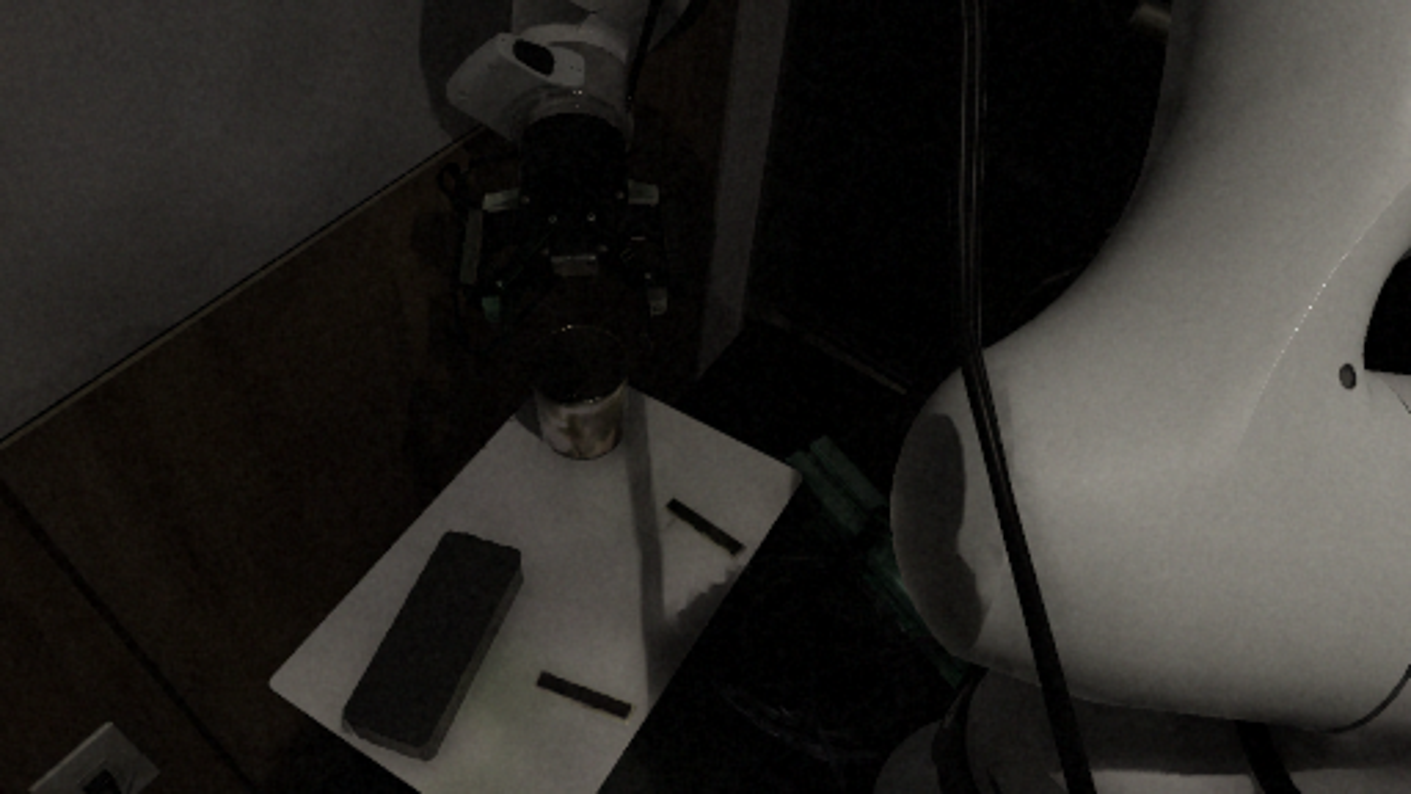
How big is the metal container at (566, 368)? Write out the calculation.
Actual size ≈ 9.1 cm
Opposite edges: (577, 325), (577, 460)
Size in the image = 460 - 325 = 135 px
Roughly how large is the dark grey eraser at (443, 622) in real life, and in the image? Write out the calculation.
Actual size ≈ 12.9 cm
Opposite edges: (382, 746), (485, 540)
Size in the image = √((485 - 382)² + (746 - 540)²) = 230 px
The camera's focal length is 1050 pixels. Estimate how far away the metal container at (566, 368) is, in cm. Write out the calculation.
Distance = focal length · actual size / size in the image = 1050 · 9.1 / 135 = 70.8 cm
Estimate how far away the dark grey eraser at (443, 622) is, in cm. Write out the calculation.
Distance = focal length · actual size / size in the image = 1050 · 12.9 / 230 = 58.9 cm
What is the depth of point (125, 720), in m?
1.02
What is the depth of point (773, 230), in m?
1.85
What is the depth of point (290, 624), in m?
1.18
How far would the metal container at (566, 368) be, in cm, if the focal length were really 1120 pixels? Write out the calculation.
Distance = focal length · actual size / size in the image = 1120 · 9.1 / 135 = 75.5 cm
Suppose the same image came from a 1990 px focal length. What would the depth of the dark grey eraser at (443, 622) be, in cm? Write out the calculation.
Distance = focal length · actual size / size in the image = 1990 · 12.9 / 230 = 111.6 cm
